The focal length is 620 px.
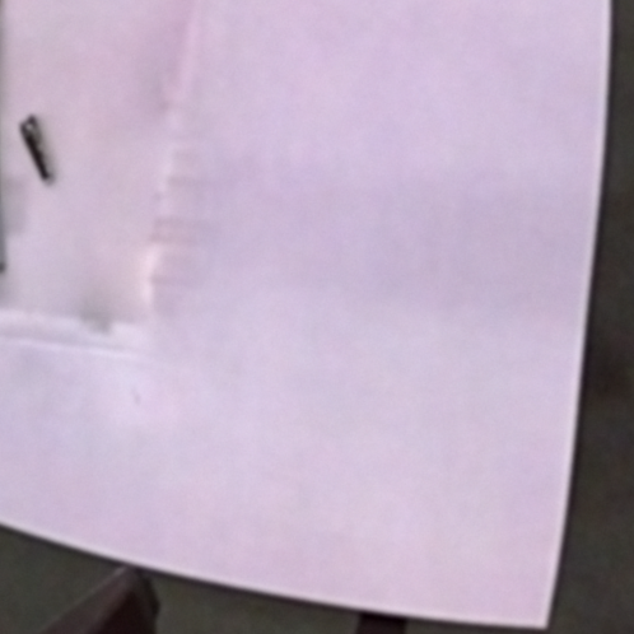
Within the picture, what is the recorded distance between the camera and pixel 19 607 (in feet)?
3.69

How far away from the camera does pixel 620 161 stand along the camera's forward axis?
36.60 inches

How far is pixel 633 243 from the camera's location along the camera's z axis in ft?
3.03

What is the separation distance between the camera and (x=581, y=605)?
929 mm
